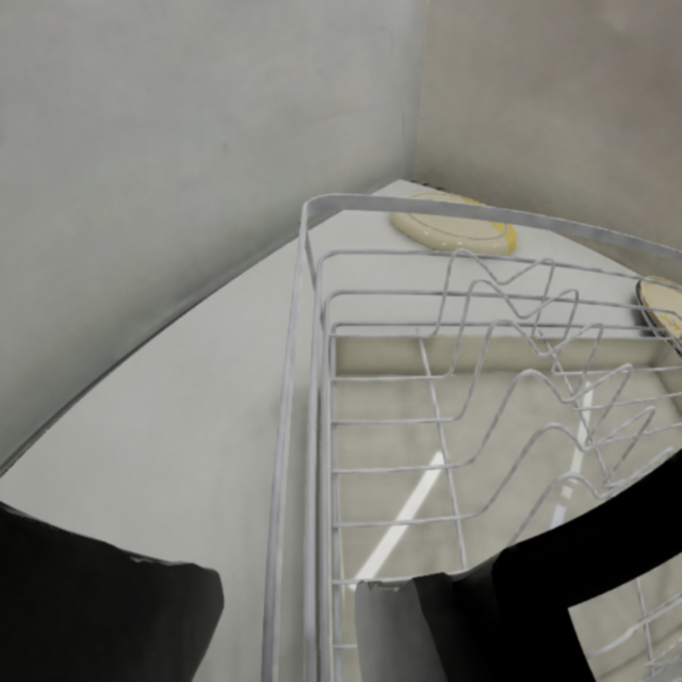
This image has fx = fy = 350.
**depth of the point at (x=386, y=534)**
18.4 centimeters

**What's the z-distance of the point at (x=516, y=500) from the camera?**
19.7 centimeters

**Next: depth of the point at (x=393, y=393) minus depth of the point at (x=335, y=554).**
11.6 centimeters

**Tell me if the point at (x=402, y=388) is beyond 40 centimeters from the camera. True or false?**
False

**Given the point at (x=224, y=417) and the point at (x=198, y=333), return the one closer to the camera.**
The point at (x=224, y=417)

**how far is it the point at (x=224, y=417) to the point at (x=198, y=333)**
10.5 centimeters

**Length of the straight line joining the point at (x=335, y=554) and the point at (x=386, y=534)?**
5.3 centimeters

